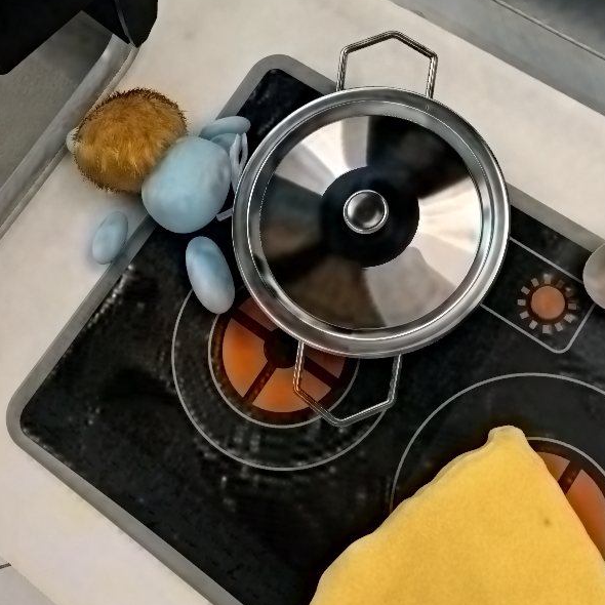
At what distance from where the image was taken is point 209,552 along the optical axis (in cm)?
32.6

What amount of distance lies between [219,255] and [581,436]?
0.503ft

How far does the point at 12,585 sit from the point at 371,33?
0.857ft

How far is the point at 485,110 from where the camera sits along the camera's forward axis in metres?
0.337

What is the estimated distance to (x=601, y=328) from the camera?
31.2cm

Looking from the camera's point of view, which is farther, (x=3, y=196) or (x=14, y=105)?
(x=14, y=105)

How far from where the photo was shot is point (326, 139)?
0.313m

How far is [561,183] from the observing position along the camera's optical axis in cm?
32.7

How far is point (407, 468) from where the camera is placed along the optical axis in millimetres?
317

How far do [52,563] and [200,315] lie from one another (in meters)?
0.110

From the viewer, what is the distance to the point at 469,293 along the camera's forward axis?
11.48 inches

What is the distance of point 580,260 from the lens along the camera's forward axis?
317 mm

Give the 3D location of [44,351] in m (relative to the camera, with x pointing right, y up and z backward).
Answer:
(-0.106, -0.019, -0.354)

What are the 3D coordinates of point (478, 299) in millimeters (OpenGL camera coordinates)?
(62, 2, -291)

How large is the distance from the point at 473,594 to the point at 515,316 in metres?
0.100

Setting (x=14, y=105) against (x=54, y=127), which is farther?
(x=14, y=105)
